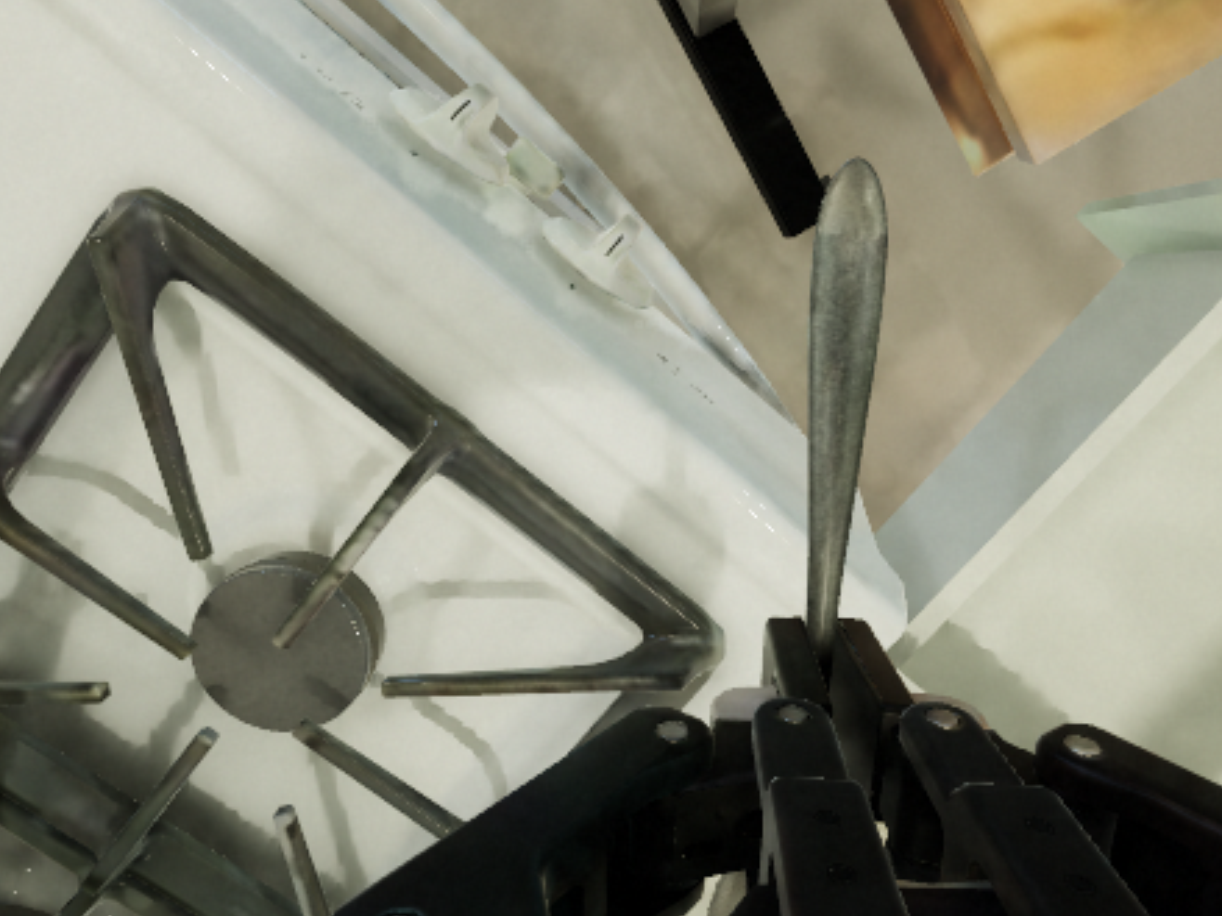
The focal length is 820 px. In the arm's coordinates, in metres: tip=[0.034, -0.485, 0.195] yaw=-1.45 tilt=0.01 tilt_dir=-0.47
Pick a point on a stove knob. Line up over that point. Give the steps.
Stove knob: at (421, 112)
Spot straight below the gripper: (748, 497)
Error right in the picture ≈ -0.129 m
Error up in the picture ≈ 0.133 m
Picture right, in the arm's axes = (cos(yaw), sin(yaw)) = (cos(-1.45), sin(-1.45)) = (0.121, -0.993)
Picture up, in the arm's axes = (-sin(yaw), cos(yaw)) = (0.993, 0.121)
Move = error right × picture right + error up × picture up = -0.129 × (0.121, -0.993) + 0.133 × (0.993, 0.121) = (0.116, 0.144) m
New position = tip + move = (0.034, -0.485) + (0.116, 0.144) = (0.150, -0.341) m
Distance to move = √(0.116² + 0.144²) = 0.185 m
Lined up before moving (within 0.02 m)? 0.185 ≥ 0.02, so no
